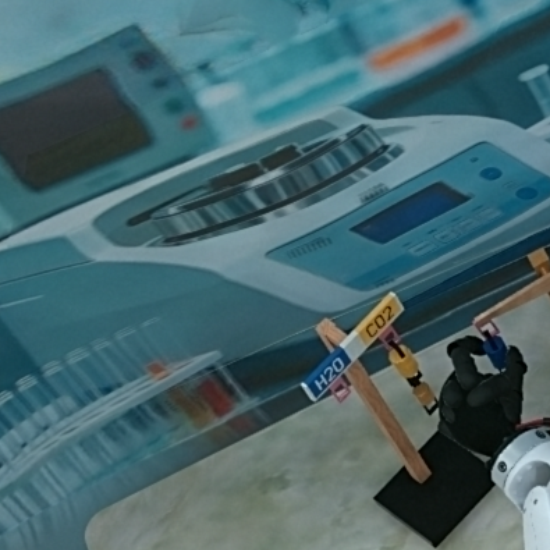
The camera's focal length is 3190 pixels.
Query: Depth to the yellow counterpoise seen at <400, 361>, please. Report lengths in feet. Use a full sentence.
Result: From the lens, the yellow counterpoise seen at <400, 361> is about 12.1 ft away.
Query: Depth to the point at <326, 408>, please. Report lengths in feet. Use a full sentence.
Result: From the lens, the point at <326, 408> is about 13.3 ft away.
Query: Depth to the point at <451, 404>, please. Report lengths in feet. Use a full sentence.
Result: From the lens, the point at <451, 404> is about 11.7 ft away.
